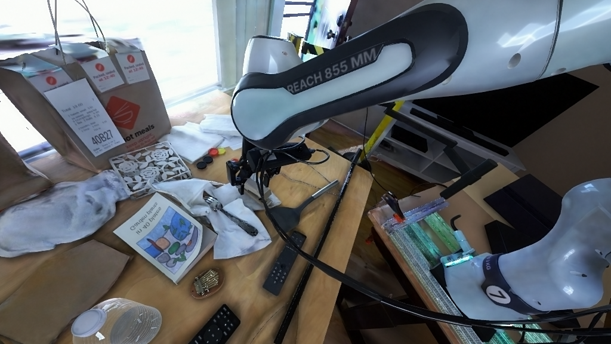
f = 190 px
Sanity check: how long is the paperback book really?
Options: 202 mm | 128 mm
202 mm

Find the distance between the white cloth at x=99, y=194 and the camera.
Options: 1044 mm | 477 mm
477 mm

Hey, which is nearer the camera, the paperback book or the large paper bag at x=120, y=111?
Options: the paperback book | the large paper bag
the paperback book

